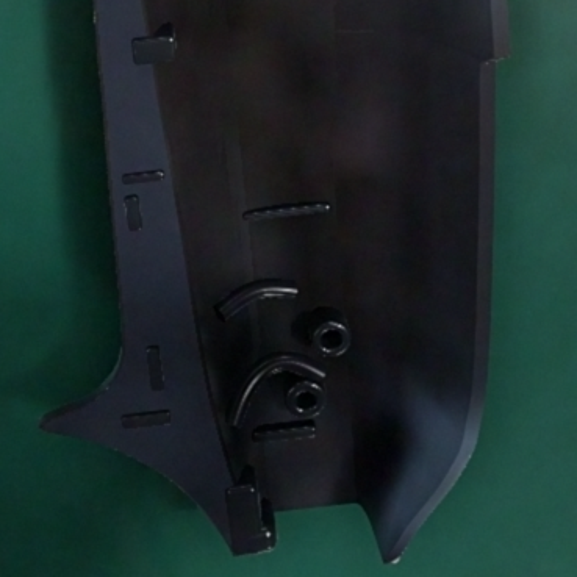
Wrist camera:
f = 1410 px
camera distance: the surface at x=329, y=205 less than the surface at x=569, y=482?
Yes
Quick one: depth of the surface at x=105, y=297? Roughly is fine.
Close to 0.15 meters.
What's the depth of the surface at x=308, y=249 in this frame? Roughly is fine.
Around 0.15 meters.
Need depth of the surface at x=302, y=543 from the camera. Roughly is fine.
I'd estimate 0.17 meters.
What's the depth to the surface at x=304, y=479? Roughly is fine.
0.16 meters, roughly.
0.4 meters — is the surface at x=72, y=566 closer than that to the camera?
Yes
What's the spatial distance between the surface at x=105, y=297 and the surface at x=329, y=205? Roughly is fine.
0.03 meters
